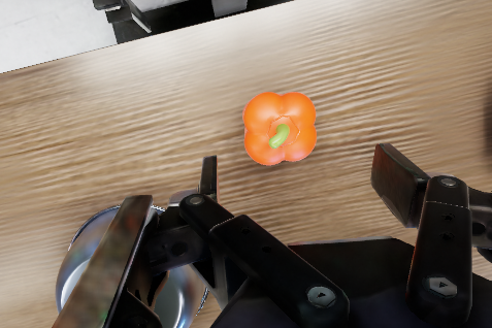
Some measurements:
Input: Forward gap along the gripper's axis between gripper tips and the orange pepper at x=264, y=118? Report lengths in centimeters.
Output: 4.3 cm.
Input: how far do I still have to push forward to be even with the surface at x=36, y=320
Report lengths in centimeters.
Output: 5.8 cm.
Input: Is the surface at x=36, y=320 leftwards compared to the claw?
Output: Yes.
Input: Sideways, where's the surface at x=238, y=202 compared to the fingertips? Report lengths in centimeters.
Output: Left by 2.2 cm.
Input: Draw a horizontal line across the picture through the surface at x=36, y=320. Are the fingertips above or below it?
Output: Above.
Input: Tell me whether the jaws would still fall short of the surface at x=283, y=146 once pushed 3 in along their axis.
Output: No.
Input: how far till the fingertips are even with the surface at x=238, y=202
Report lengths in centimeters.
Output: 8.1 cm.
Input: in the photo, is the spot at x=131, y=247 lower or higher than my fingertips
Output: Lower.
